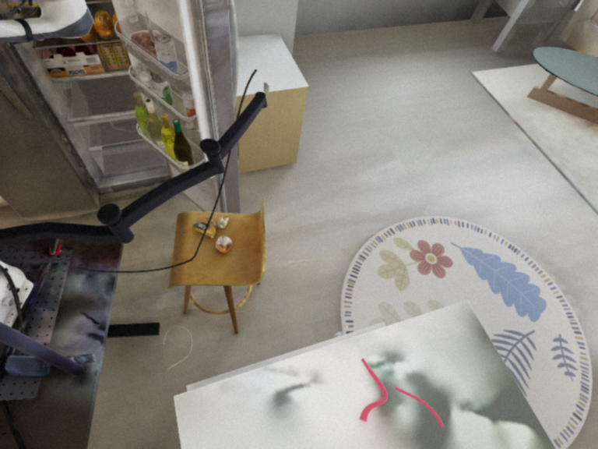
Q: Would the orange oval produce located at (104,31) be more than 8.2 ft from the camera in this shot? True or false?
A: False
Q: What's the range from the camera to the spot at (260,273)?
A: Approx. 5 ft
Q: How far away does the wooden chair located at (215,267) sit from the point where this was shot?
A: Approx. 5 ft
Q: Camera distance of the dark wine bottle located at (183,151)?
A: Approx. 5 ft
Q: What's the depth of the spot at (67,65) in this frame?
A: Approx. 6 ft
